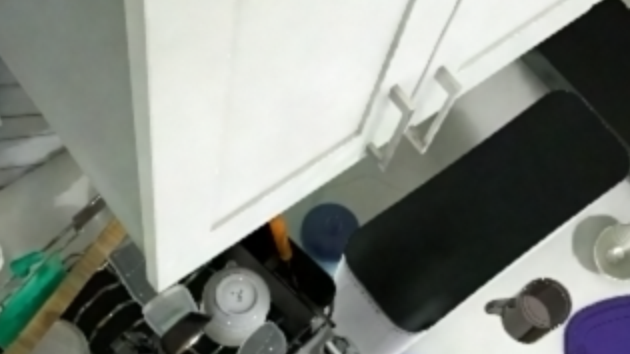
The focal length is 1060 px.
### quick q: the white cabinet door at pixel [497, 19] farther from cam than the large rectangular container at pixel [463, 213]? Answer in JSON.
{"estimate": false}

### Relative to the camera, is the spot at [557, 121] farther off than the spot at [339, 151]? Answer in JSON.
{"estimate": true}

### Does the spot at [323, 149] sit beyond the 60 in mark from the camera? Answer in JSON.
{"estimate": false}

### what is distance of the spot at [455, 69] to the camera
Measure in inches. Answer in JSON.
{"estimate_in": 41.2}

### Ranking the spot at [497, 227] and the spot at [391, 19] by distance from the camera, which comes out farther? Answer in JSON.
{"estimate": "spot at [497, 227]"}

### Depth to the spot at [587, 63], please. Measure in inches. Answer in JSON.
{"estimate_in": 58.6}

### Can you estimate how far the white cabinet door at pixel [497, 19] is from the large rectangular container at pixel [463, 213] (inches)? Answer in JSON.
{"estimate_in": 11.3}

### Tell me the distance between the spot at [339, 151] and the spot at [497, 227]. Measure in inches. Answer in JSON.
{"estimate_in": 11.4}

